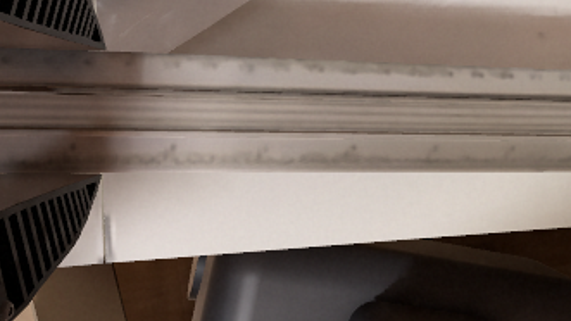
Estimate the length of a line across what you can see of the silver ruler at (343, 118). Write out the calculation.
Actual span ~ 3.2 cm
Opposite edges: (343, 60), (343, 172)
Span in the image = 172 - 60 = 112 px
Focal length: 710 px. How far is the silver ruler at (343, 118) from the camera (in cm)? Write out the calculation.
Depth = focal length * actual span / span in the image = 710 * 3.2 / 112 = 20.3 cm
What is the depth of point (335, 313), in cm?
74.7
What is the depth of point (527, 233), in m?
1.072
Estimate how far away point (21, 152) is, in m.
0.178
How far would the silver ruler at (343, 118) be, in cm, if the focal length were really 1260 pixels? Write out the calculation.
Depth = focal length * actual span / span in the image = 1260 * 3.2 / 112 = 36.0 cm
